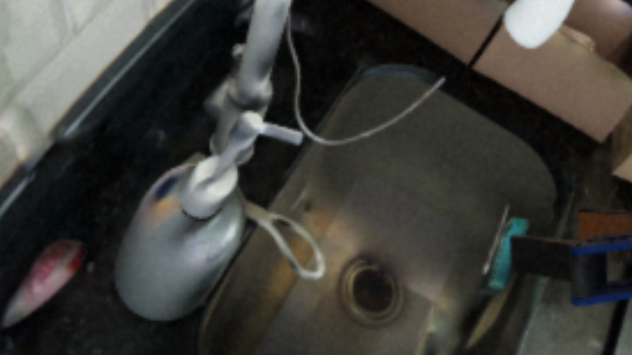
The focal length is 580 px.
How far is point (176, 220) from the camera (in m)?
0.410
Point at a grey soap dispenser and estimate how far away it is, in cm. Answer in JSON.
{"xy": [164, 254], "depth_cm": 41.5}
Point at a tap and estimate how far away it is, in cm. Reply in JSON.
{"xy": [247, 95], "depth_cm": 47.8}
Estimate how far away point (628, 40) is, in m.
0.610
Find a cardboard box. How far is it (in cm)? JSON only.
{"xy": [450, 26], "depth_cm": 62.6}
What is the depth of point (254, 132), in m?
0.351
